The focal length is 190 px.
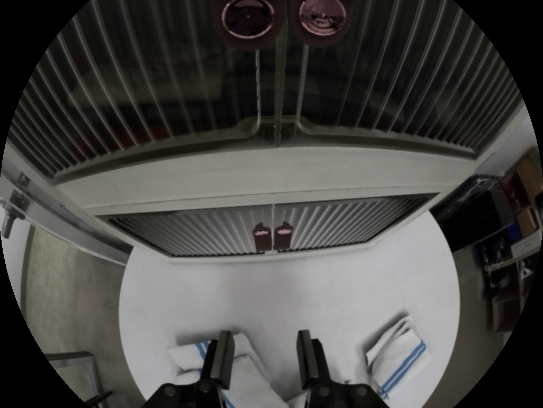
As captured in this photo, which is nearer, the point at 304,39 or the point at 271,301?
the point at 304,39

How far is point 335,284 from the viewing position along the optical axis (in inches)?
13.60

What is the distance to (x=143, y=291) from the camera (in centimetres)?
32.4

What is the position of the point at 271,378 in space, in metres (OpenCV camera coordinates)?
(0.001, 0.339, 0.255)

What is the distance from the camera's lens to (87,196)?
0.349 ft

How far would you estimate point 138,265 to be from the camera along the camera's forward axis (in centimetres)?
35.1

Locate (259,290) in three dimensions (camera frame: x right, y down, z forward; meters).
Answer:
(-0.024, 0.169, 0.342)

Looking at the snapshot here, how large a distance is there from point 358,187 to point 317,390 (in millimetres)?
134

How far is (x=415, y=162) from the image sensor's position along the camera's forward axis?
0.347 feet

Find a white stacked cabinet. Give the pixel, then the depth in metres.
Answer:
[229,217], 0.175 metres

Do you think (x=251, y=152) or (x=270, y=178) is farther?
(x=270, y=178)

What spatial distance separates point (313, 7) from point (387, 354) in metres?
0.463

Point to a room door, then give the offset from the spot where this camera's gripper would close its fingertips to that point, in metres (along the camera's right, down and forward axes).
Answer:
(61, 228), offset (-0.544, -0.022, 0.161)

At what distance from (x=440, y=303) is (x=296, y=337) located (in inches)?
15.55

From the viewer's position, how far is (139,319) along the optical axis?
29.3cm

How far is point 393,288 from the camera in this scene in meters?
0.333

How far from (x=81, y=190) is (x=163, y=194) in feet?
0.265

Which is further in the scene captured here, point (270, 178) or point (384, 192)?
point (384, 192)

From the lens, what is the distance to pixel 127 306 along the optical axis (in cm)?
30.3

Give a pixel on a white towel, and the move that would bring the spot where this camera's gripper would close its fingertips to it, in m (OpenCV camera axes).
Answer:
[396, 368], offset (0.251, 0.240, 0.107)
